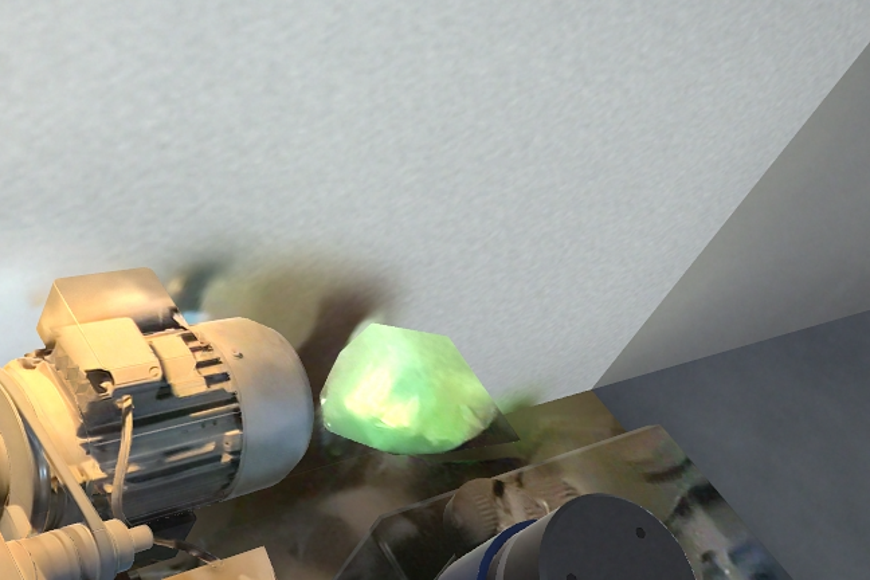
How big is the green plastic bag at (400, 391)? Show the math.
Actual size ~ 26.0 cm
Edges: (326, 378), (499, 409)
Size in the image = sqrt((499 - 326)**2 + (409 - 378)**2) = 176 px
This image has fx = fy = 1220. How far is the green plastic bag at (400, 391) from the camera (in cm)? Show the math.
Distance = focal length * actual size / size in the image = 1220 * 26.0 / 176 = 180.2 cm
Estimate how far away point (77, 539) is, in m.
0.967
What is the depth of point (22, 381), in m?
1.119
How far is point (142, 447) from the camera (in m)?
1.115
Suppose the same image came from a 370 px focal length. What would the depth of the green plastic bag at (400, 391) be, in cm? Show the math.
Distance = focal length * actual size / size in the image = 370 * 26.0 / 176 = 54.7 cm
